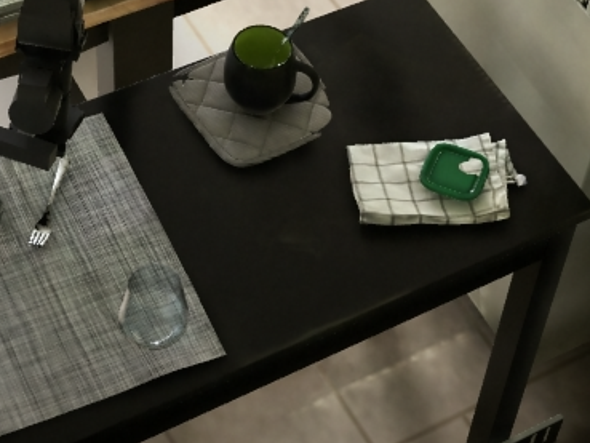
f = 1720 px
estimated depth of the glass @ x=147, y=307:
2.17 metres
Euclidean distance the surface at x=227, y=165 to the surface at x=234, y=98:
0.10 metres
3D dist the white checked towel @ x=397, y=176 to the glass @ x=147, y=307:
0.46 metres
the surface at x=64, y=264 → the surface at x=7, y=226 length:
0.10 metres
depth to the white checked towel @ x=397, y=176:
2.44 metres
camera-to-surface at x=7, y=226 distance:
2.36 metres
